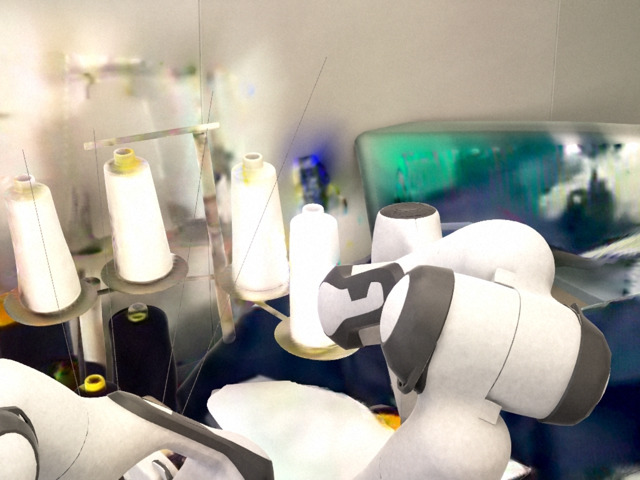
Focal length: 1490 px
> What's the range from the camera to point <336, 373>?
It's 7.8 feet away.
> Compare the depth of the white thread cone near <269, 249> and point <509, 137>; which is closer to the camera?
It's the white thread cone near <269, 249>.
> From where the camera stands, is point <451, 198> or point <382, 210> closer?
Point <382, 210> sits closer.
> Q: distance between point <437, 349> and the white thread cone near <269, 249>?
Roughly 2.9 feet.
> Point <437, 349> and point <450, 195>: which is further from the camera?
Point <450, 195> is the more distant one.
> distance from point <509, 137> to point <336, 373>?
Roughly 2.0 feet.
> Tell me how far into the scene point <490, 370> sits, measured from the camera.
Looks like 4.4 feet.
